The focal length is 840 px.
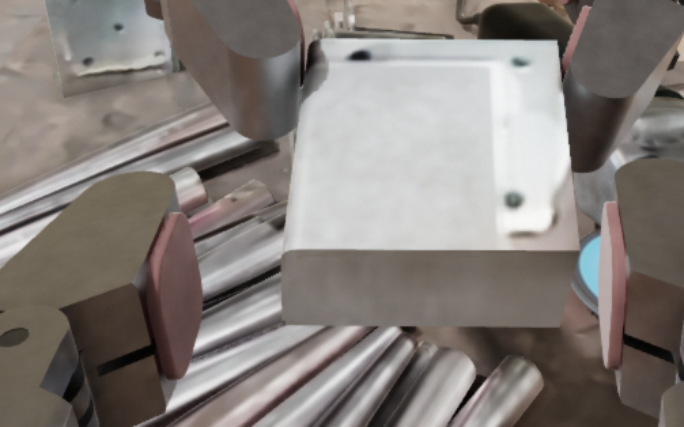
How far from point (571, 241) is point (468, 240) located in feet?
0.082

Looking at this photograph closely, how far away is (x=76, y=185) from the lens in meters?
0.469

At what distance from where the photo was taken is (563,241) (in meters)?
0.198

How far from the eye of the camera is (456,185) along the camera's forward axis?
0.688 feet

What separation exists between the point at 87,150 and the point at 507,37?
0.273m

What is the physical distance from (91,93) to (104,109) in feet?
0.070

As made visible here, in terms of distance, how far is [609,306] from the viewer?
163 millimetres

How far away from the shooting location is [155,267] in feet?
0.565

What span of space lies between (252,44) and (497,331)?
0.821 feet

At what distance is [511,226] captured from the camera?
0.662ft

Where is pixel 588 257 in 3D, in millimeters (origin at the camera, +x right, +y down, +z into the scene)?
(135, 24, 451)

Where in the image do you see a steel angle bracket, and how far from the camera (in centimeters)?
(412, 208), 20.7 centimeters

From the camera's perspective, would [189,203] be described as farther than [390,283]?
Yes

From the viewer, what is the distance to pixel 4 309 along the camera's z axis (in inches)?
6.36

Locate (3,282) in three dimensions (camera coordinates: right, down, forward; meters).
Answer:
(-0.063, 0.013, 0.169)

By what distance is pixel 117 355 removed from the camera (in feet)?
0.558

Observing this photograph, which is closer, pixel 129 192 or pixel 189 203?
pixel 129 192
